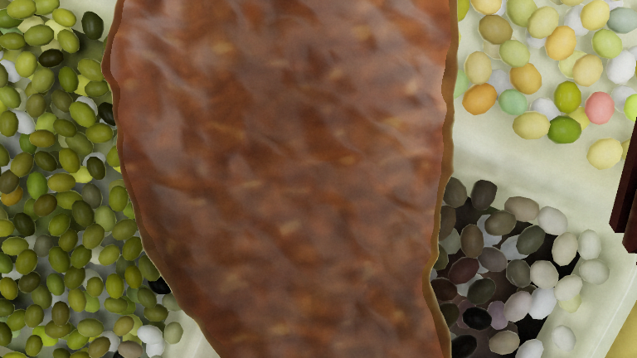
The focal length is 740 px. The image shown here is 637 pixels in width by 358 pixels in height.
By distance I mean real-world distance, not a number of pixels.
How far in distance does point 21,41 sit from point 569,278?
0.120 m

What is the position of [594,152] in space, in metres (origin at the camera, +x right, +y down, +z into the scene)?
(0.057, -0.005, 0.154)

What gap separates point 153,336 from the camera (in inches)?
6.09

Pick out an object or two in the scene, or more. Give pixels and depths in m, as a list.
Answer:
- pale pinkish-grey bean (515, 307): 0.155 m
- pale yellow bean (547, 18): 0.147 m
- dark olive bean (12, 183): 0.148 m

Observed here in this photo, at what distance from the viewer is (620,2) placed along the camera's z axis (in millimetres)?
152

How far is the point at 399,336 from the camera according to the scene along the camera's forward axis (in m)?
0.135

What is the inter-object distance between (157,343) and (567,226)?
0.089 m

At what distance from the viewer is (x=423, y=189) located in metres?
0.131

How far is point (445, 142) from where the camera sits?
130mm

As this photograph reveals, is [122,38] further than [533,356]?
No

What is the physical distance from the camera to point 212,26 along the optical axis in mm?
126

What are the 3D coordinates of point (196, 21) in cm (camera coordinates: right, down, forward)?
(-2.1, -2.7, 12.7)

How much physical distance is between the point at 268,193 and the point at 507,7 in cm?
6.3

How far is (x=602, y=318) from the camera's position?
6.05 inches

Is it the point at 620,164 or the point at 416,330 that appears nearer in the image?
the point at 416,330

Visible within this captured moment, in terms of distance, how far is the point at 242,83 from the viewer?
128 millimetres
